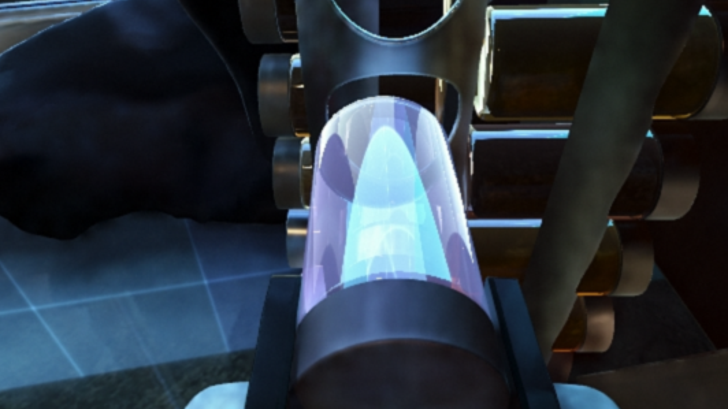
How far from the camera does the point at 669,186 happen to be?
0.23 m

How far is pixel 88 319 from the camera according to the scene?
0.41m

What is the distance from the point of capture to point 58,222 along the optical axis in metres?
0.44

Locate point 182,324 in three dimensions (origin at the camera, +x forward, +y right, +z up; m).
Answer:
(0.406, -0.130, -0.086)

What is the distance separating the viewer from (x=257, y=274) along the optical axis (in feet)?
1.44

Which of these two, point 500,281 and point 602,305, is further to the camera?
point 602,305

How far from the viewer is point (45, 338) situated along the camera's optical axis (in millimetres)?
398

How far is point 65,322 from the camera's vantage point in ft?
1.34

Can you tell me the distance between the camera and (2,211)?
0.41 metres

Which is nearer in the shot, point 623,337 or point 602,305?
point 602,305

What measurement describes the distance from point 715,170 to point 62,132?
1.479 ft

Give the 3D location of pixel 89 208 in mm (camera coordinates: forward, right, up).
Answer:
(455, -222, -3)

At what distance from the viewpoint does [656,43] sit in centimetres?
17.3

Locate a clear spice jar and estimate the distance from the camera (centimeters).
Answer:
(407, 193), 13.0 centimeters

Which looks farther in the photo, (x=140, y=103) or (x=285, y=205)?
(x=140, y=103)

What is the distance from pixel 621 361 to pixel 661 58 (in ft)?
0.89

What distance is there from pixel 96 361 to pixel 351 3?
30.4 cm

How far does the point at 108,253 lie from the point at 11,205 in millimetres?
77
